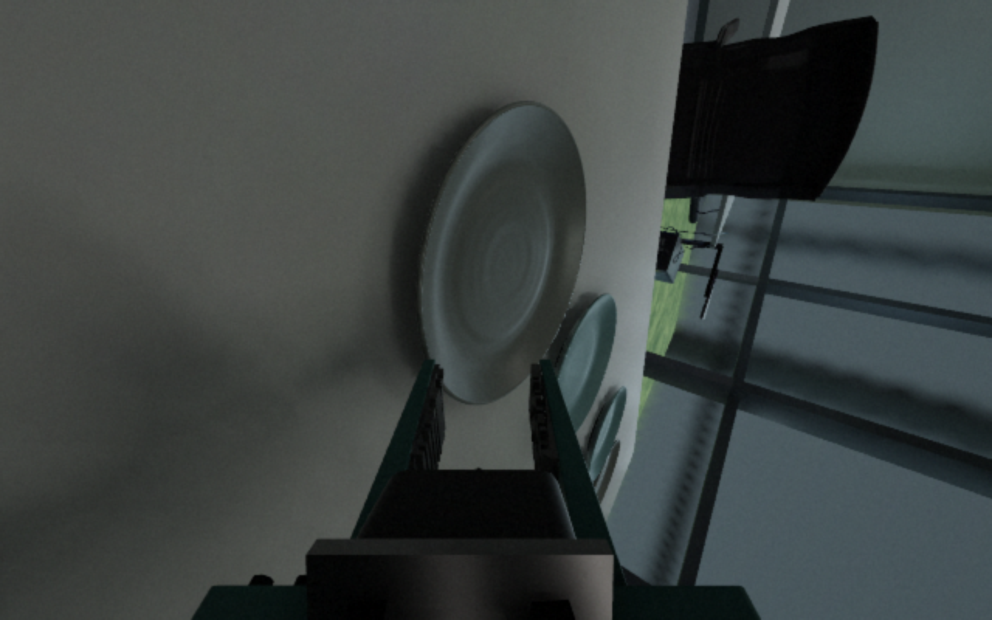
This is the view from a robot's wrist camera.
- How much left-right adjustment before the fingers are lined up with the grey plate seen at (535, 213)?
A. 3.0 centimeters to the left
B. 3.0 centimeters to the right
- B
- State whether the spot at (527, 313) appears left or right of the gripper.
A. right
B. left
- A
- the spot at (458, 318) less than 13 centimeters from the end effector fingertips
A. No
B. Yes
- B
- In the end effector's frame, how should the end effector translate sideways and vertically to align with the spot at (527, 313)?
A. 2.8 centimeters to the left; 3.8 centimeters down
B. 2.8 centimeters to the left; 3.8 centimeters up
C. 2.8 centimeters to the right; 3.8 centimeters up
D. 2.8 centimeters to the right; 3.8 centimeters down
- D
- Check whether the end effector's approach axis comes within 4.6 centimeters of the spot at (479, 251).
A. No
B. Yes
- B
